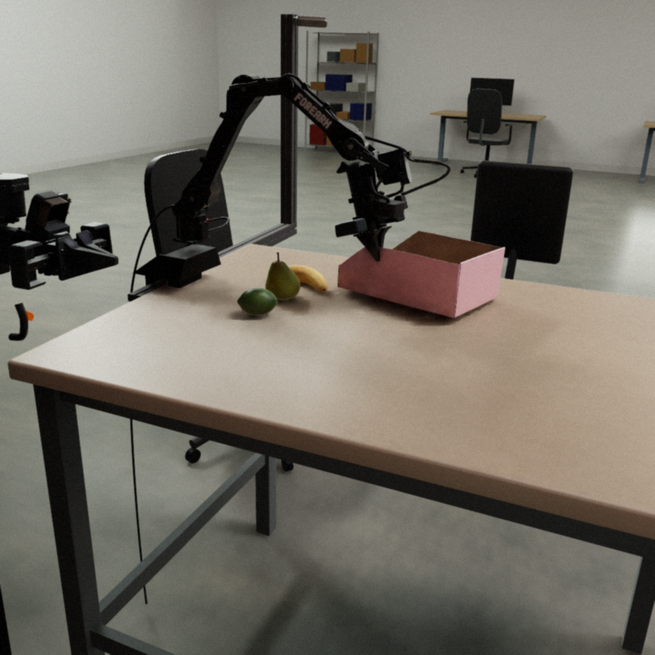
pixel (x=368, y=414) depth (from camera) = 1.07m
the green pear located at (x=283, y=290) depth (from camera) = 1.53m
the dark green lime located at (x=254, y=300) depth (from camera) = 1.43m
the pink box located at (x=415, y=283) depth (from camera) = 1.48m
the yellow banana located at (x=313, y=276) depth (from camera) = 1.63m
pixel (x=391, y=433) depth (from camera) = 1.02m
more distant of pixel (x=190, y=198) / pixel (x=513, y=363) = Pixel (x=190, y=198)
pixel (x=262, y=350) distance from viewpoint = 1.29m
